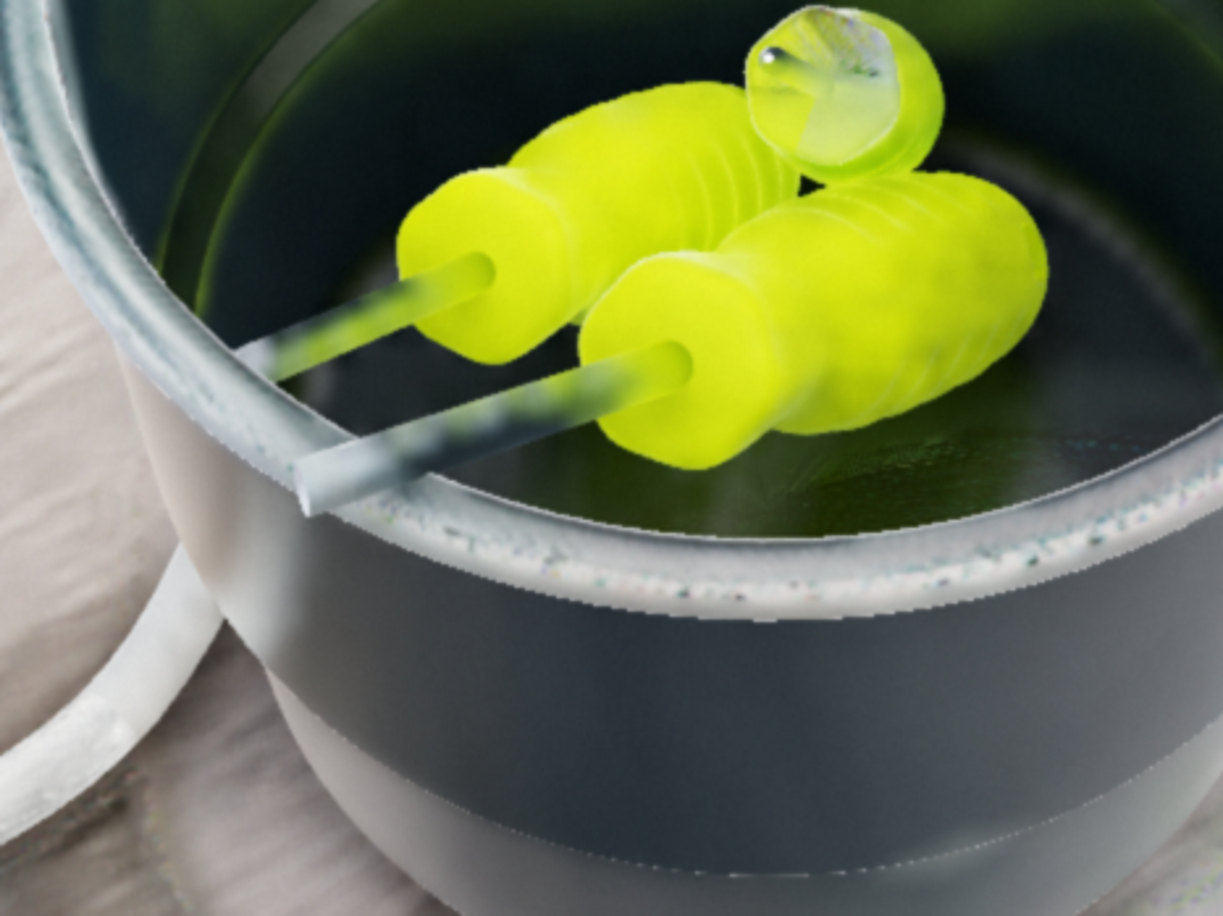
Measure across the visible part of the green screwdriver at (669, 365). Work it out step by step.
True size ≈ 2.4 cm
Opposite edges: (635, 262), (704, 469)
Size in the image = sqrt((704 - 635)^2 + (469 - 262)^2) = 218 px
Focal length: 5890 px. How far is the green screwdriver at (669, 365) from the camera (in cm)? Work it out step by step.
Distance from the camera = focal length * true size / size in the image = 5890 * 2.4 / 218 = 64.8 cm
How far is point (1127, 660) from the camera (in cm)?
62.3
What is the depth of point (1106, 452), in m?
0.724
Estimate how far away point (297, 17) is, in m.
0.710
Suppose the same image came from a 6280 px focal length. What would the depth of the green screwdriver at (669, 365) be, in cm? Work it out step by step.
Distance from the camera = focal length * true size / size in the image = 6280 * 2.4 / 218 = 69.1 cm
